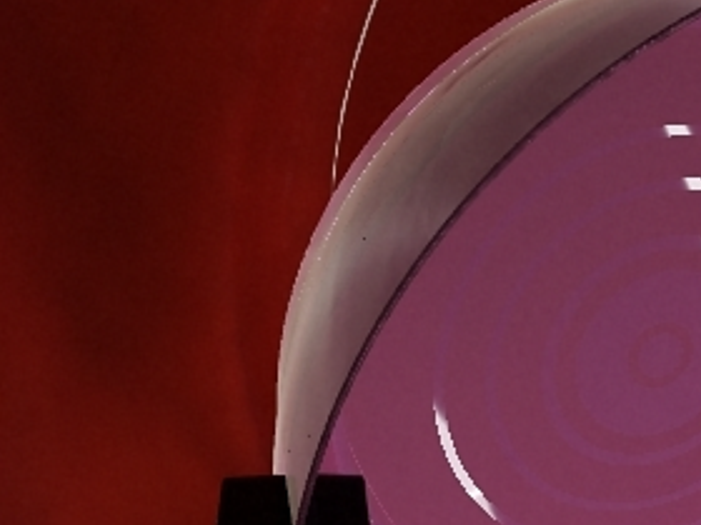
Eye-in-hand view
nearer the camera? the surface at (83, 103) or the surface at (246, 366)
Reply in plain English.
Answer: Closer: the surface at (83, 103)
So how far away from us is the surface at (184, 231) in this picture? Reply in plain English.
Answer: Its depth is about 16.6 centimeters.
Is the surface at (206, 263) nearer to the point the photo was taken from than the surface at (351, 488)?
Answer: No
